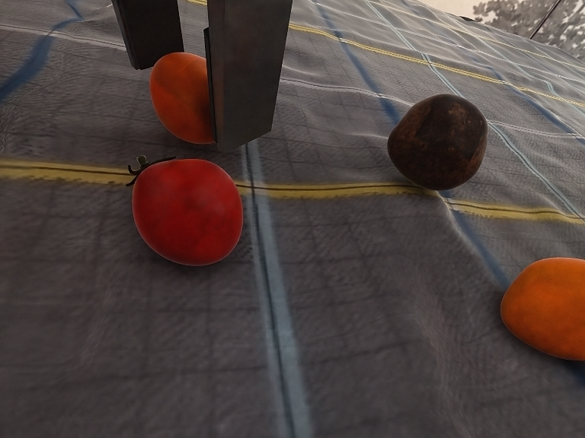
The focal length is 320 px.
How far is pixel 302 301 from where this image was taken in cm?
10.6

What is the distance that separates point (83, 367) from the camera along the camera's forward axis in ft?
0.253

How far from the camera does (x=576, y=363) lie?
0.108 meters

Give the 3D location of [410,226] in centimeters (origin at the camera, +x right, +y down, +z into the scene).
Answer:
(4.9, 0.3, 13.3)

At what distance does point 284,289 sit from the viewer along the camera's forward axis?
108 mm

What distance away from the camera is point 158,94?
12.2 centimetres

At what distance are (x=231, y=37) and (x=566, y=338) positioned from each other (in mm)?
135

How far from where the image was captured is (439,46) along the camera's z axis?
424 millimetres

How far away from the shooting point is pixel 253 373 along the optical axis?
0.285ft

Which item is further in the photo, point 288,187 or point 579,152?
point 579,152

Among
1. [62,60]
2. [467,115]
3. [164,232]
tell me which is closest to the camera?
[164,232]

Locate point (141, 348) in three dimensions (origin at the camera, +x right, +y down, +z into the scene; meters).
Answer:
(-0.039, 0.033, 0.082)

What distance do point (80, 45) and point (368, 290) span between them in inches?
7.72

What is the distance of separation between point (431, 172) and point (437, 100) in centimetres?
2.9

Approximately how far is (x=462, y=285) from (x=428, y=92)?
0.699 ft

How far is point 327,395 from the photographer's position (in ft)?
0.287

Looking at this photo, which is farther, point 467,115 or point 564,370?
point 467,115
